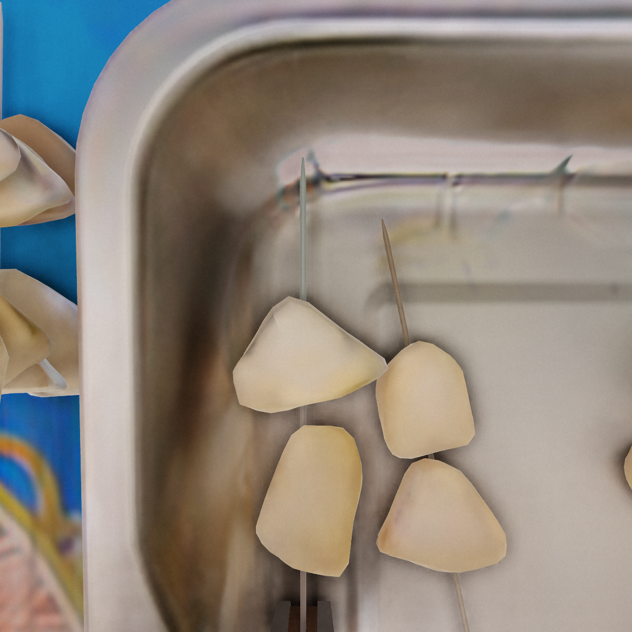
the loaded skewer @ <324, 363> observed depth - 0.130 m
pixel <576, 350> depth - 0.150 m
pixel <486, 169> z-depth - 0.147 m
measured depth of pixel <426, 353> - 0.136 m
